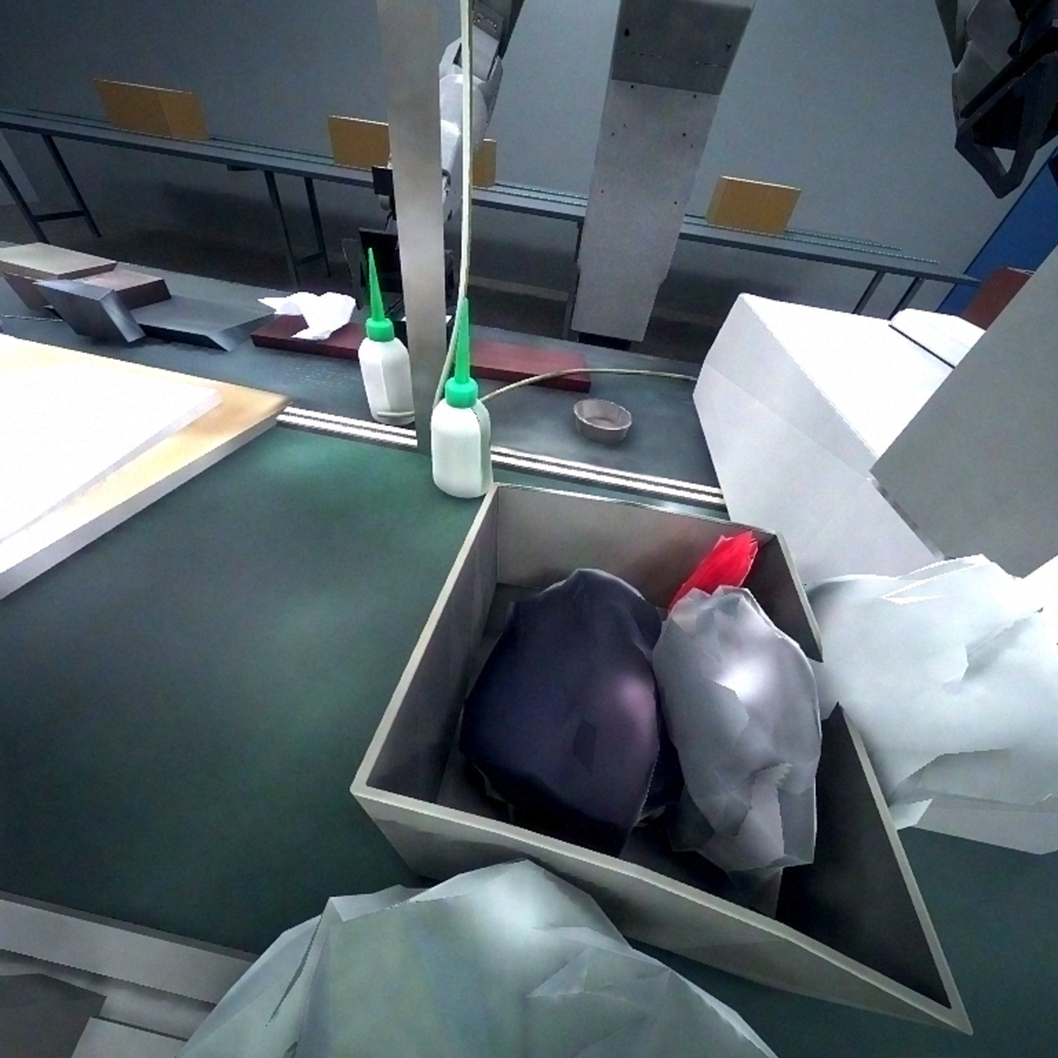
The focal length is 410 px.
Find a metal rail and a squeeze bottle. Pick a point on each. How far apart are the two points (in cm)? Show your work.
Metal rail: at (522, 463), depth ≈ 47.0 cm
Squeeze bottle: at (451, 463), depth ≈ 39.0 cm
Gap across the image ≈ 6.8 cm
Depth gap = 47.0 - 39.0 = 8.0 cm
Distance = sqrt(gap across the image^2 + depth gap^2) = sqrt(6.8^2 + 8.0^2) = 10.5 cm
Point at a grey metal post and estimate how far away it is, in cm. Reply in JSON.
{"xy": [419, 178], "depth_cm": 29.9}
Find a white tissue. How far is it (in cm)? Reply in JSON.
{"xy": [331, 312], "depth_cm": 61.6}
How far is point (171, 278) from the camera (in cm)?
79.3
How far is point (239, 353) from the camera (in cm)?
60.2
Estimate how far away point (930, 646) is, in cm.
15.6
